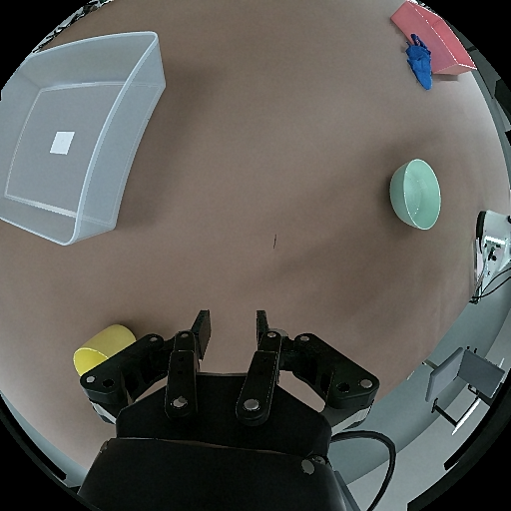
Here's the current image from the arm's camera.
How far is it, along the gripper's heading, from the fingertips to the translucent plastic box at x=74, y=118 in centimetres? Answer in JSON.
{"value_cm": 7.9}

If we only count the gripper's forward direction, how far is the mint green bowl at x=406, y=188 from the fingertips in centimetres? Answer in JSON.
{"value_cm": 14.9}

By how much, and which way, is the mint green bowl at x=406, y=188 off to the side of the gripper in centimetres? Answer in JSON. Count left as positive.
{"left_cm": -29.7}

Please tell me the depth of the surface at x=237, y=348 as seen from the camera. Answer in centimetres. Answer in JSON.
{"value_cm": 29.3}

